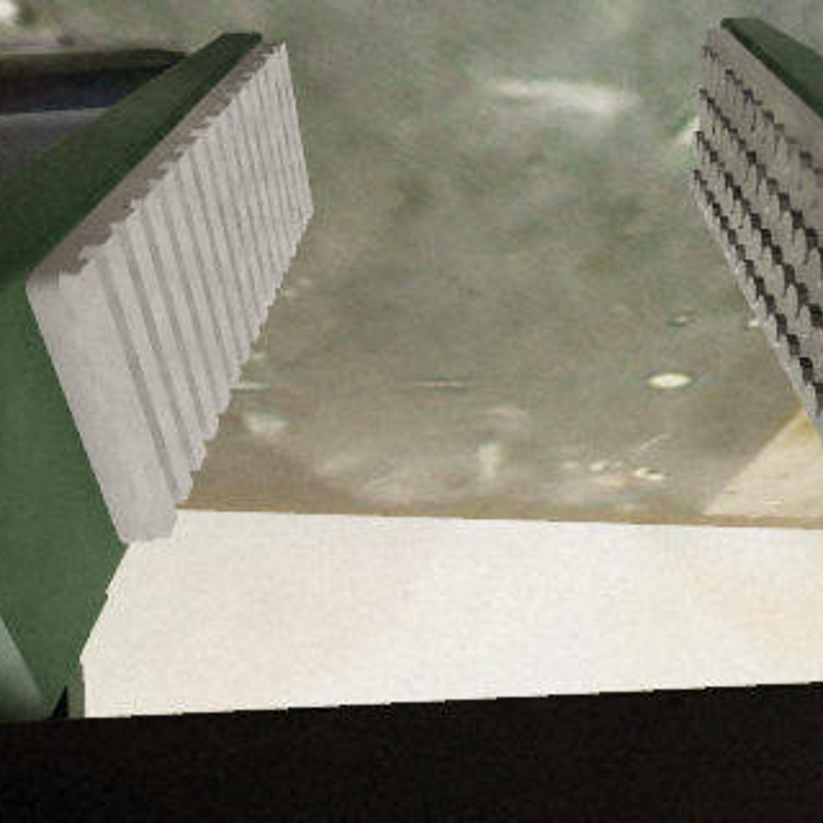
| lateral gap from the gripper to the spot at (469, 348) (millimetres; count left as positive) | +9 |
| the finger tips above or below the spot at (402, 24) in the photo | below |
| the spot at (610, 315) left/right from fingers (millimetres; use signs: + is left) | -28 |
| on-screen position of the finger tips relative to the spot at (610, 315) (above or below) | above |
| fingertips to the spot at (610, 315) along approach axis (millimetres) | 86 |
